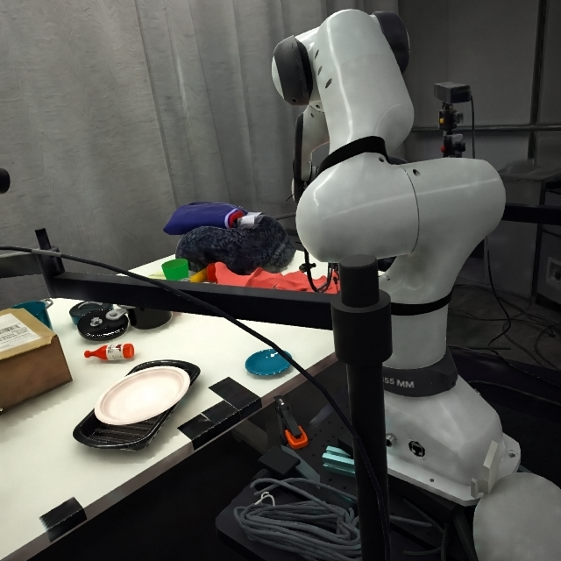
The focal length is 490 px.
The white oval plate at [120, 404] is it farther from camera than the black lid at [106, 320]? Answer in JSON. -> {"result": false}
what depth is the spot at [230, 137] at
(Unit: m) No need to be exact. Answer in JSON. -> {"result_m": 2.1}
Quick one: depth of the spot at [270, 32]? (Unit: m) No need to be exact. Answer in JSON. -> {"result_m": 2.2}
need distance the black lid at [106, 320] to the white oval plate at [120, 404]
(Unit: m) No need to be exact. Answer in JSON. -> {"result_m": 0.4}
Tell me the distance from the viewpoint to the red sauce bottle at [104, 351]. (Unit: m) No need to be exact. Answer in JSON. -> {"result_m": 1.1}
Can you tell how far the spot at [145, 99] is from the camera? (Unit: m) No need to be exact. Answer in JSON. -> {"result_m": 1.8}
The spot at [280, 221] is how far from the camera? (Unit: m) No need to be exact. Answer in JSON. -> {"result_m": 2.5}
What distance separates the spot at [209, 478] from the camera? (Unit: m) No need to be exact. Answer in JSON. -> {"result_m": 1.8}
